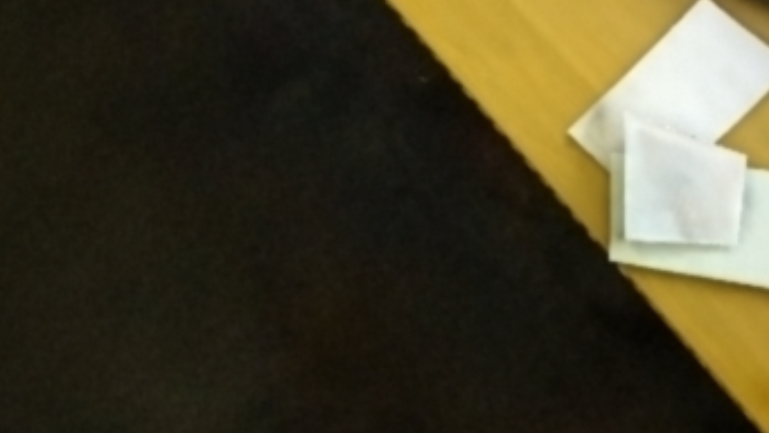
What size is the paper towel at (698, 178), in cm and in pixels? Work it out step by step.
Real size ≈ 10.9 cm
Edge pixels: (625, 176), (743, 180)
Size in pixels = √((743 − 625)² + (180 − 176)²) = 118 px
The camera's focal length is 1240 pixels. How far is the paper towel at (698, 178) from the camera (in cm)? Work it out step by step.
Distance = focal length × real size / size in pixels = 1240 × 10.9 / 118 = 114.5 cm
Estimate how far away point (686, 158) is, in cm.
117.6
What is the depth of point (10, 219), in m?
2.322
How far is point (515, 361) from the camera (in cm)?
192.9
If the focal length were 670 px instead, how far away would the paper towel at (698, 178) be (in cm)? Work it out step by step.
Distance = focal length × real size / size in pixels = 670 × 10.9 / 118 = 61.9 cm
